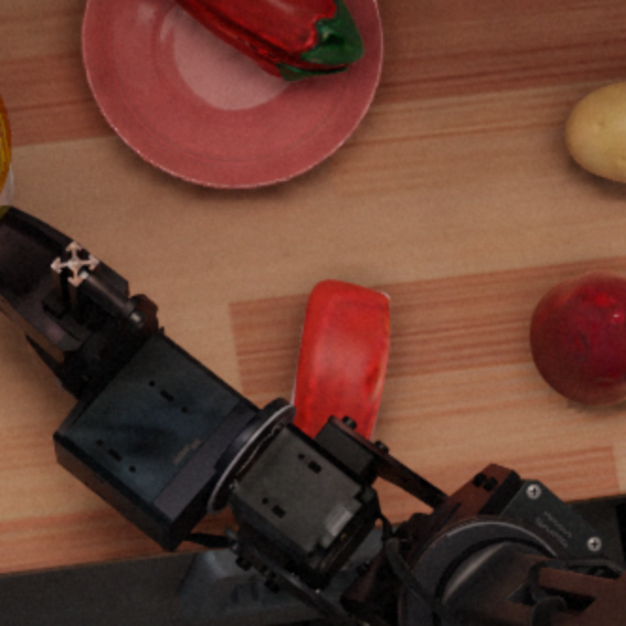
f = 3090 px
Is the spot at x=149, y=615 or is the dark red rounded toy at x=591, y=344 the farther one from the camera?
The spot at x=149, y=615
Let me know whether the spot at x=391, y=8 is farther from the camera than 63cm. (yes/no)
Yes
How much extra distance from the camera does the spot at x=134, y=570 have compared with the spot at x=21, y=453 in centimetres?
16.8cm
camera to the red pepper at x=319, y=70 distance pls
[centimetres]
98.5cm
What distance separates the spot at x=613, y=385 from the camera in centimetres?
96.8cm
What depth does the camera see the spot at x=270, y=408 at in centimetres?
89.5cm
